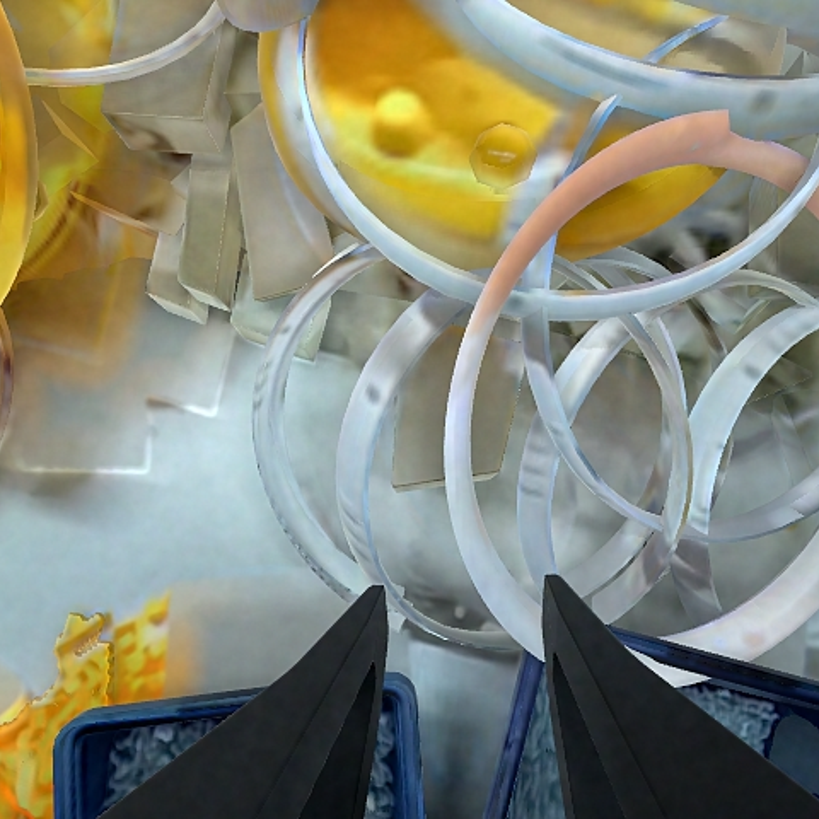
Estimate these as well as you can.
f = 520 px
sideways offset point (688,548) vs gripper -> 8.6 centimeters to the right
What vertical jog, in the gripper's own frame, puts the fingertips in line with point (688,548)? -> 4.9 centimeters down
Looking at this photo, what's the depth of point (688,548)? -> 20.3 centimeters
